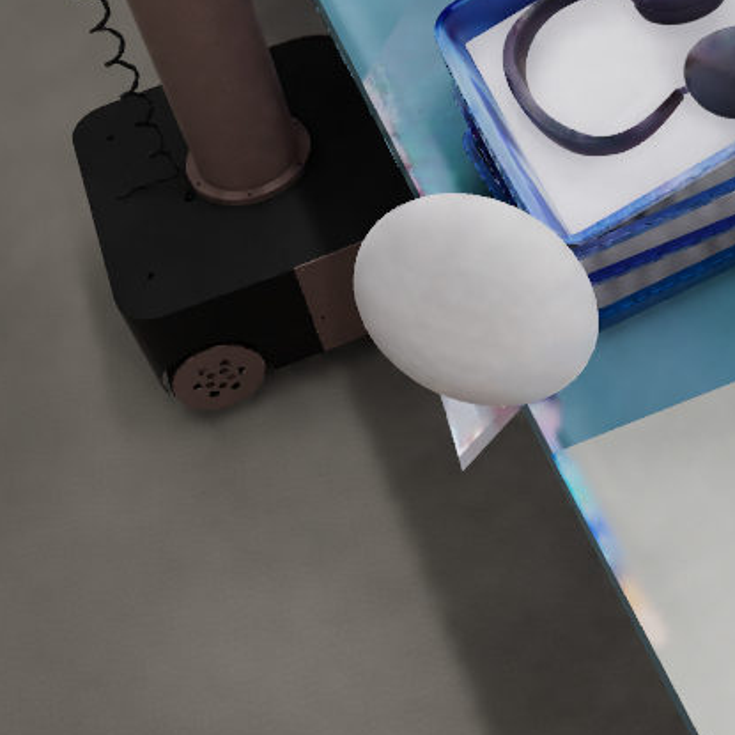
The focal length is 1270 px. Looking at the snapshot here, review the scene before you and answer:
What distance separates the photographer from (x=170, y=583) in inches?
71.09

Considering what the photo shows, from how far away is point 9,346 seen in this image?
84.00 inches

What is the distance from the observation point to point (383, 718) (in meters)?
1.627

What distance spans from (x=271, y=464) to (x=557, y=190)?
1.059m

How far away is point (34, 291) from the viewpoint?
2.199m

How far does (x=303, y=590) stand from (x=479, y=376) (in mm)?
984

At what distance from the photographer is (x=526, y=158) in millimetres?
921

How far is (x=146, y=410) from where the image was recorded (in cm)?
199.8

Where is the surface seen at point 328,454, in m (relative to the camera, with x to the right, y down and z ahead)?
(-0.056, 0.126, 1.881)

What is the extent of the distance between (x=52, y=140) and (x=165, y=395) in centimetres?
69.2

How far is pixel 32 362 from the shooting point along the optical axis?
2.103 m

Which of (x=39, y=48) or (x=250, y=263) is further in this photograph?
(x=39, y=48)

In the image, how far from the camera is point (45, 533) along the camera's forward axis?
1.898 m

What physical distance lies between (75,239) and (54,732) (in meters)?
0.890

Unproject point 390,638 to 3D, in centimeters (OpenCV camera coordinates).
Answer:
(3.2, 35.4, 168.9)

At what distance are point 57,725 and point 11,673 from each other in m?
0.109

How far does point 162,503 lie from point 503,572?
1.697ft

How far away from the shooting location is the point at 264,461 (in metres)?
1.896

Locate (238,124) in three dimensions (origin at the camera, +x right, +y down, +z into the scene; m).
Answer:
(-0.179, -0.338, 1.772)
